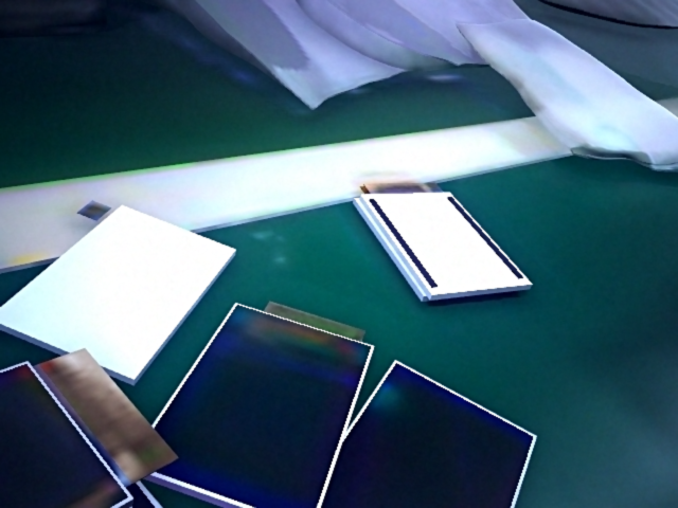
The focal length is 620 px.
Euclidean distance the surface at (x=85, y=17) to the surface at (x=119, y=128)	4.6 inches
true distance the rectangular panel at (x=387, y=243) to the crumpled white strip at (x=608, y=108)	9.0 inches
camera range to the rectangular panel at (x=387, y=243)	9.2 inches
